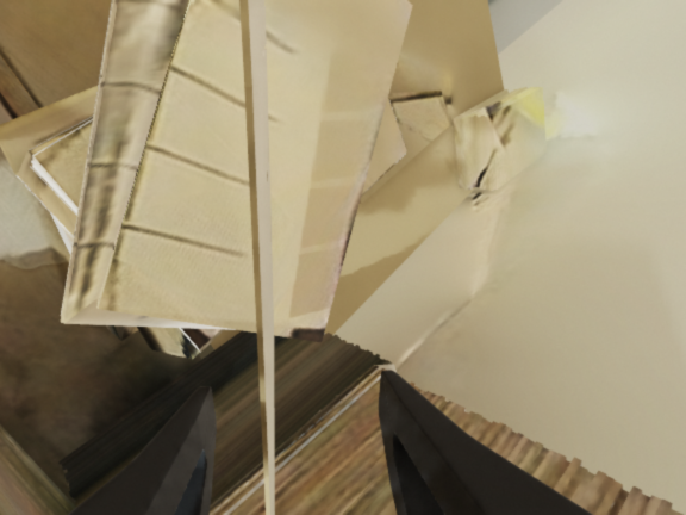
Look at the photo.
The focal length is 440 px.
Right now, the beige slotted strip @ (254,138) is 0.064 meters from the gripper tips.
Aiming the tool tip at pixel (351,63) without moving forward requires 0.060 meters to the right and 0.057 meters up.
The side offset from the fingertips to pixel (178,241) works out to 0.077 meters to the left.
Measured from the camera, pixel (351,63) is 0.381 meters away.
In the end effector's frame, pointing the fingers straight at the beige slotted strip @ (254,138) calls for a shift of 0.008 meters to the left and 0.064 meters up.
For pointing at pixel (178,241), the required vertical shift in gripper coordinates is down.
